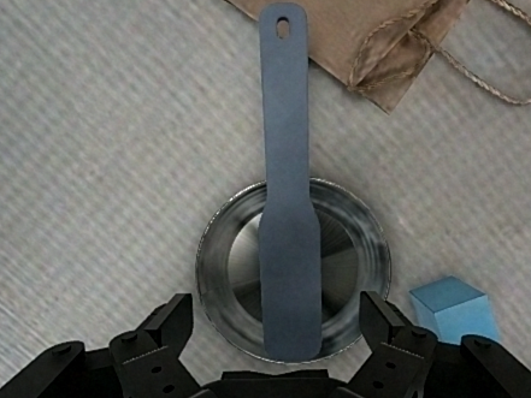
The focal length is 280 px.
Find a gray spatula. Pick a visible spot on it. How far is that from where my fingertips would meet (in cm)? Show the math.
Where the fingertips would meet: pixel (276, 305), depth ≈ 14.8 cm
Gray spatula: pixel (289, 230), depth ≈ 16.6 cm
Forward = object depth - fingertip depth = 16.6 - 14.8 = 1.8 cm
Right of the fingertips ≈ 0.7 cm
Down from the fingertips ≈ -3.9 cm
Distance = sqrt(forward^2 + right^2 + down^2) = sqrt(1.8^2 + 0.7^2 + (-3.9)^2) = 4.4 cm
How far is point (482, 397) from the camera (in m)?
0.088
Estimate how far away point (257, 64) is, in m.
0.186
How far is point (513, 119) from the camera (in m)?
0.194
